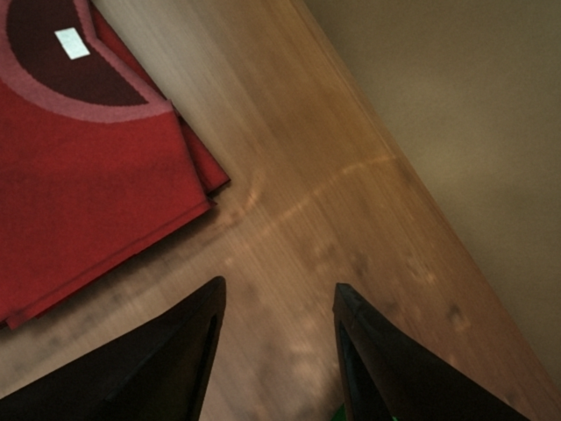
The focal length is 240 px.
Say which is nearer to the lens: pixel column 188, row 74 or pixel column 506, row 287.
Answer: Pixel column 188, row 74
Is pixel column 323, row 393 out past 23 cm from the camera? Reply YES or NO.
Answer: NO
distance from camera to pixel column 242, row 183? No need to be exact.
Answer: About 19 cm
I'd like to know the distance between pixel column 365, row 288 and pixel column 188, row 74. No need to be exact.
Answer: About 23 cm
